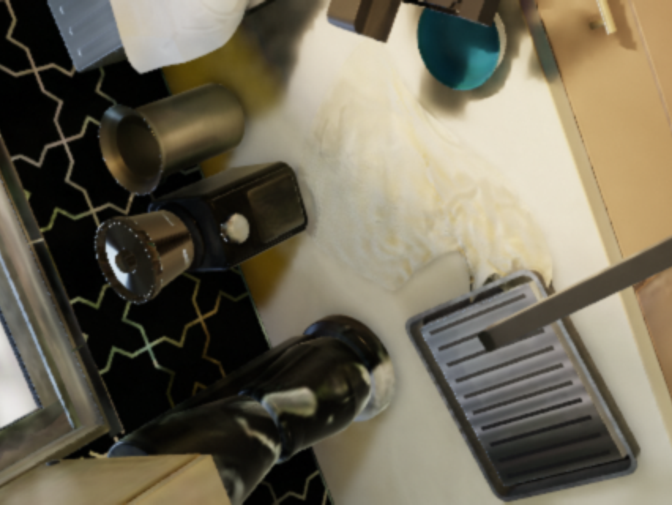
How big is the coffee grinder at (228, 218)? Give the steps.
Physical span: about 30.3 cm
Edge pixels: (102, 271), (299, 189)
Apparent span = sqrt((299 - 102)^2 + (271 - 189)^2) = 213 px
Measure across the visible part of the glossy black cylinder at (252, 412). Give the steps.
Physical span: about 14.9 cm
Edge pixels: (229, 374), (282, 462)
Apparent span = sqrt((282 - 229)^2 + (462 - 374)^2) = 103 px
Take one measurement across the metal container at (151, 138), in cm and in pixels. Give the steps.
Physical span: about 21.1 cm
Edge pixels: (105, 162), (234, 97)
Apparent span = sqrt((234 - 105)^2 + (162 - 97)^2) = 144 px
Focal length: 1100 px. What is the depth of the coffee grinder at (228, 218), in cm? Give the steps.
Distance from the camera = focal length * physical span / apparent span = 1100 * 30.3 / 213 = 156.5 cm
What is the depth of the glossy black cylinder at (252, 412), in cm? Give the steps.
Distance from the camera = focal length * physical span / apparent span = 1100 * 14.9 / 103 = 159.1 cm
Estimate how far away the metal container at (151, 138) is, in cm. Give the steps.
Distance from the camera = focal length * physical span / apparent span = 1100 * 21.1 / 144 = 161.2 cm
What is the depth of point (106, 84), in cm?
163.8
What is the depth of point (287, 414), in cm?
148.0
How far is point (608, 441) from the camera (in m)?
1.375
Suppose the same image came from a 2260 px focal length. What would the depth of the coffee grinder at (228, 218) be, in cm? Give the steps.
Distance from the camera = focal length * physical span / apparent span = 2260 * 30.3 / 213 = 321.5 cm
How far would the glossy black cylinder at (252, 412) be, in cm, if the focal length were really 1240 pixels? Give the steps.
Distance from the camera = focal length * physical span / apparent span = 1240 * 14.9 / 103 = 179.4 cm
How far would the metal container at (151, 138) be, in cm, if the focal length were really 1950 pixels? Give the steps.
Distance from the camera = focal length * physical span / apparent span = 1950 * 21.1 / 144 = 285.7 cm
